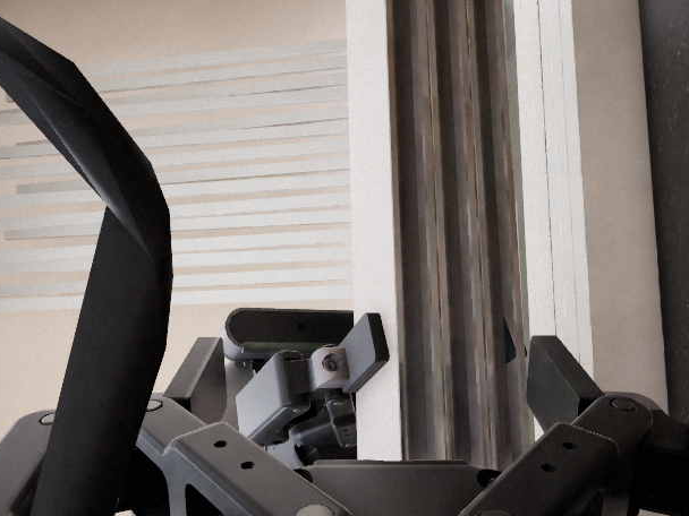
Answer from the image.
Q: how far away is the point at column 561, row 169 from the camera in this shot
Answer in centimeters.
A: 40.5 centimeters.
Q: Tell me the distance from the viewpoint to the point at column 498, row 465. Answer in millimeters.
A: 261 millimeters.
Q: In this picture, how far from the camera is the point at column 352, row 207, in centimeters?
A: 29.5 centimeters.
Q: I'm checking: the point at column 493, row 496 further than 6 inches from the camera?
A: No.
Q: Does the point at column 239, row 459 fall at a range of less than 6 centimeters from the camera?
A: No.
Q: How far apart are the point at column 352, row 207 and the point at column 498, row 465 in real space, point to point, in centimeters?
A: 13.0 centimeters.
